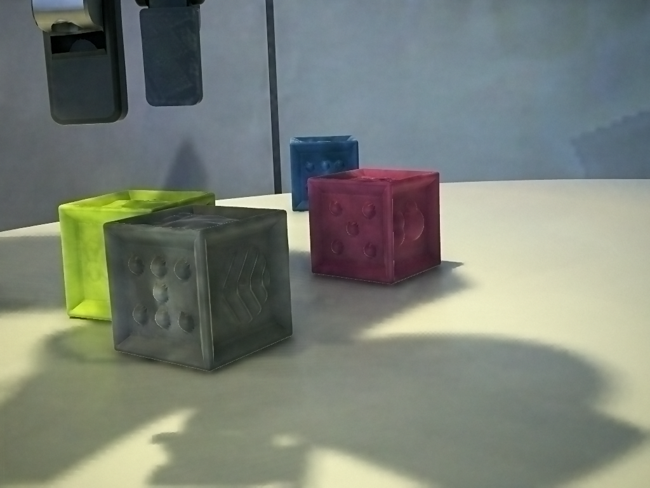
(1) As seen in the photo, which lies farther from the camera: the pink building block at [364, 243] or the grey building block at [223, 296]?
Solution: the pink building block
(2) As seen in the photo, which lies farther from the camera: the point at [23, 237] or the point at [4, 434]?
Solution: the point at [23, 237]
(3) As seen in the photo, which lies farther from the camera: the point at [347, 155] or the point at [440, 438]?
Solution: the point at [347, 155]
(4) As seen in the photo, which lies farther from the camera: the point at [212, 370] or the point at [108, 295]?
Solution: the point at [108, 295]
